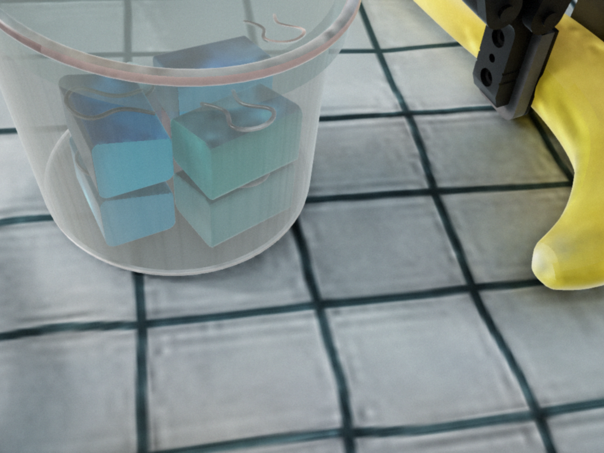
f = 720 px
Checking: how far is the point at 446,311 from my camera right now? That's 20.0 centimeters.
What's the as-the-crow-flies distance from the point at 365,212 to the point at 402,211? It comes to 1.2 centimeters.
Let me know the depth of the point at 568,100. 22.7 centimeters.
